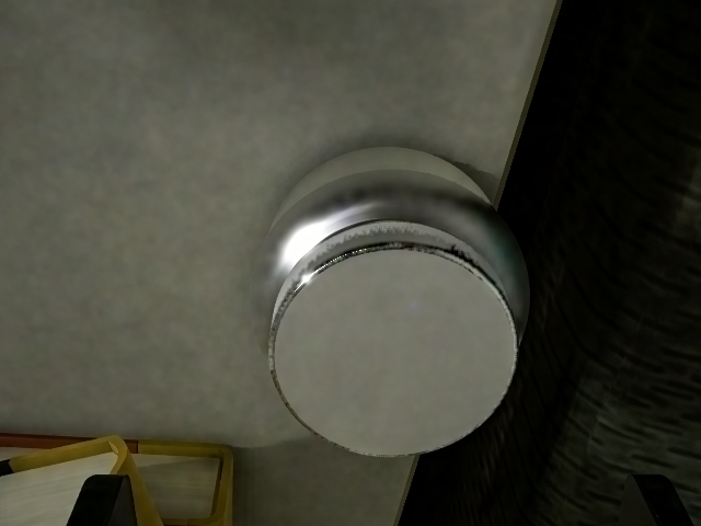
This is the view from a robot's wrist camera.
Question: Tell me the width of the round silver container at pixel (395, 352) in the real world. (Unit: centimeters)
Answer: about 6.2 centimeters

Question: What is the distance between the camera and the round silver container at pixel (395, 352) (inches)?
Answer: about 8.1 inches

